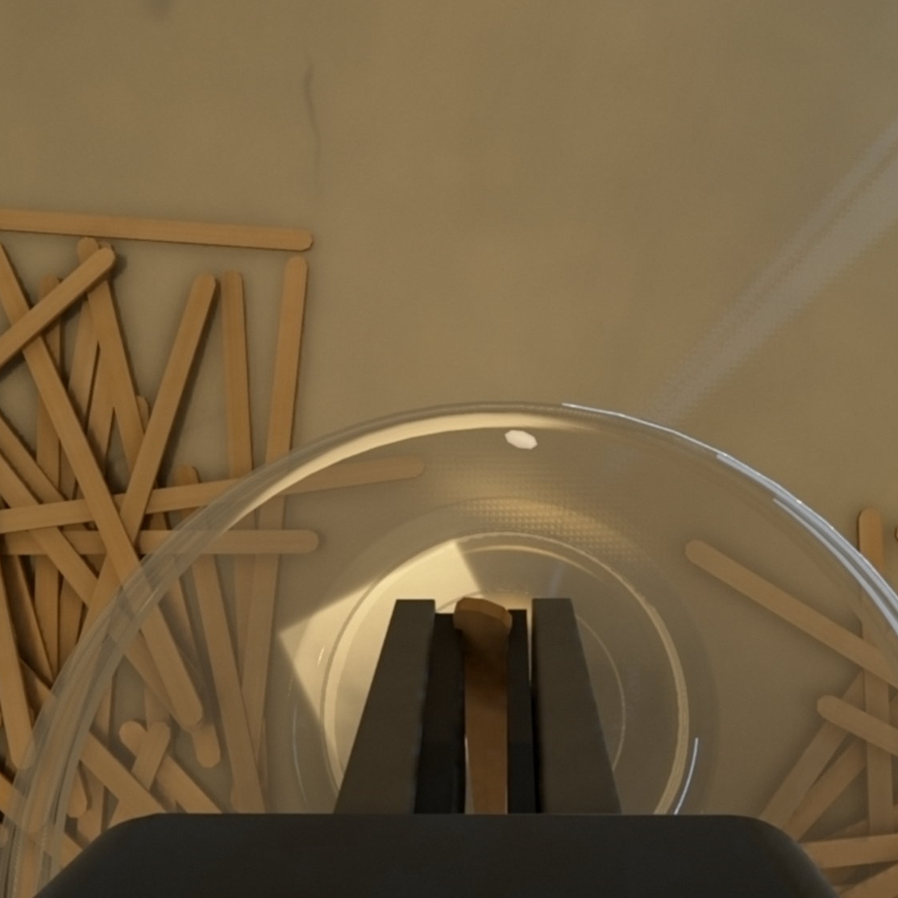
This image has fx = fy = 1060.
Tell me how much farther the gripper must advance to line up with the wooden stick at x=8, y=517. [inches]
about 5.3 inches

So is the wooden stick at x=8, y=517 left of the fingers, or right of them?
left

